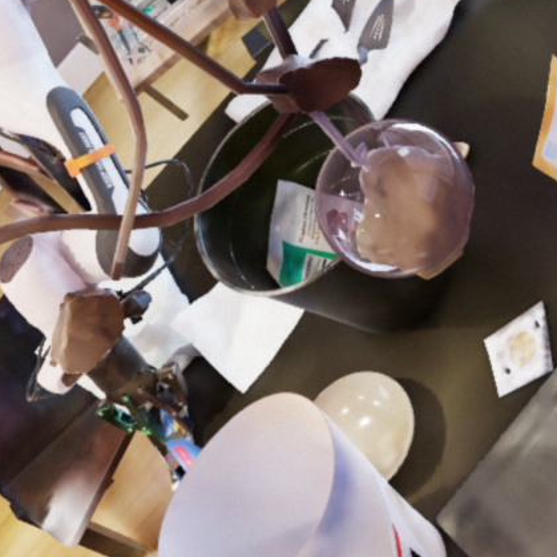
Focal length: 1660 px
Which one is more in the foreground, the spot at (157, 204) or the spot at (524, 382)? spot at (524, 382)
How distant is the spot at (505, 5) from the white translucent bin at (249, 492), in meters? 0.80
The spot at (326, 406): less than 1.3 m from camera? Nope.
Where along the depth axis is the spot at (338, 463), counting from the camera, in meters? 1.76
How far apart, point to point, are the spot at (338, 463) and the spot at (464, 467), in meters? 0.33
